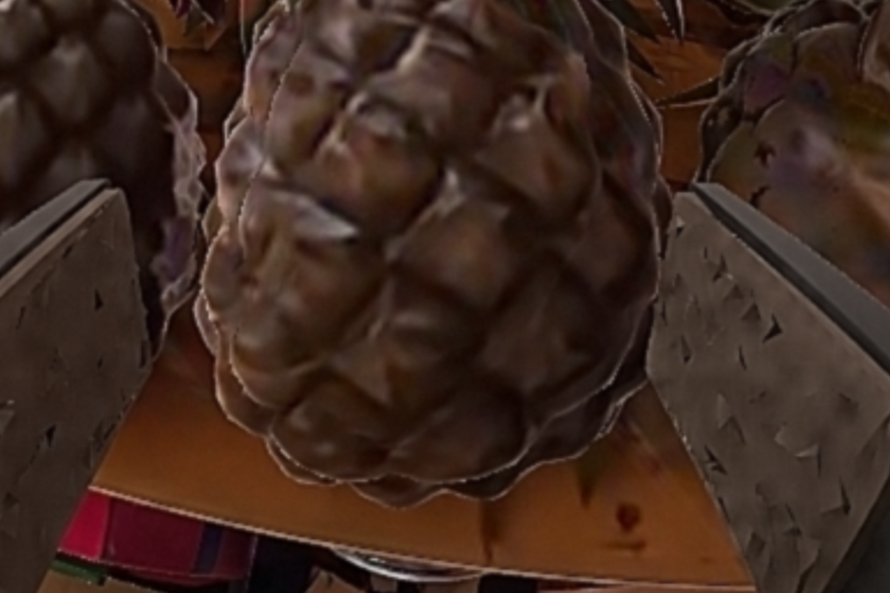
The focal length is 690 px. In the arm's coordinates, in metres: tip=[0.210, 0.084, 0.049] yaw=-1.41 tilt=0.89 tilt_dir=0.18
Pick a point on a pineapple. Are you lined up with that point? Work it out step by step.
Pineapple: at (522, 188)
Where the gripper would land, going straight down: (403, 355)
Error right in the picture ≈ 0.019 m
Error up in the picture ≈ 0.023 m
Picture right, in the arm's axes = (cos(yaw), sin(yaw)) = (cos(-1.41), sin(-1.41)) = (0.160, -0.987)
Picture up, in the arm's axes = (-sin(yaw), cos(yaw)) = (0.987, 0.160)
Move = error right * picture right + error up * picture up = 0.019 * (0.160, -0.987) + 0.023 * (0.987, 0.160) = (0.026, -0.015) m
New position = tip + move = (0.210, 0.084) + (0.026, -0.015) = (0.236, 0.069) m
Length of the move = sqrt(0.026^2 + (-0.015)^2) = 0.030 m
Lined up (within 0.02 m)? 0.030 >= 0.02, so no
